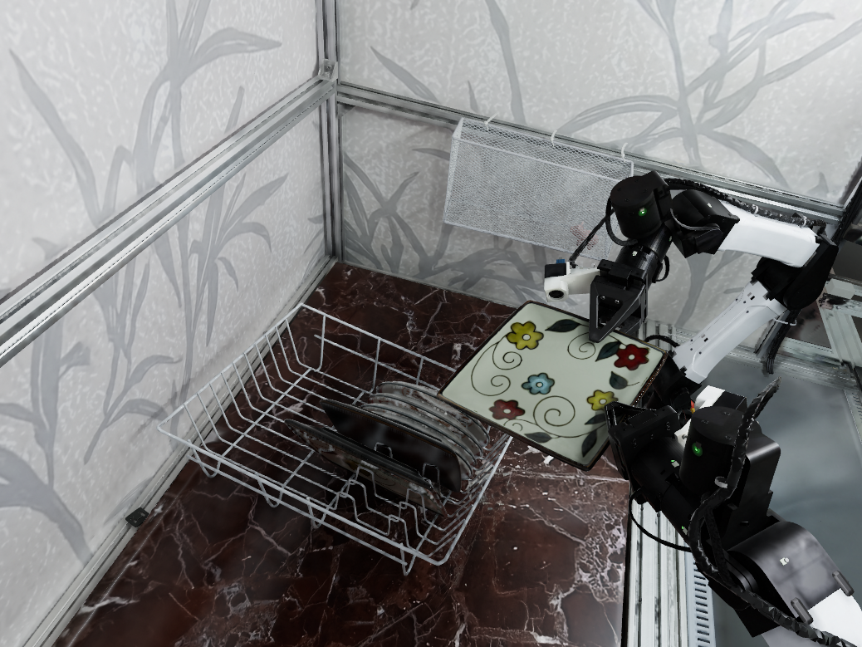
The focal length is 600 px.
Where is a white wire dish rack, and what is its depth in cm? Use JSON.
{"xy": [413, 553], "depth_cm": 77.2}
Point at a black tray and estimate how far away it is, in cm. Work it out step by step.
Position in the image: (359, 453)
Endpoints: (286, 424), (439, 498)
Apparent size = sqrt((439 - 286)**2 + (498 - 424)**2) = 170 px
Actual size ~ 22.0 cm
Depth = focal length * actual size / apparent size = 600 * 22.0 / 170 = 77.6 cm
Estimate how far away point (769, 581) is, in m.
0.460
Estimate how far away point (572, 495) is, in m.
1.021
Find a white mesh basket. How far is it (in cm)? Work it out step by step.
Position in the image: (451, 169)
Endpoints: (449, 163), (604, 199)
Apparent size = sqrt((604 - 449)**2 + (199 - 163)**2) = 159 px
Actual size ~ 29.3 cm
Depth = focal length * actual size / apparent size = 600 * 29.3 / 159 = 110.6 cm
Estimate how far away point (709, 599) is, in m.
0.926
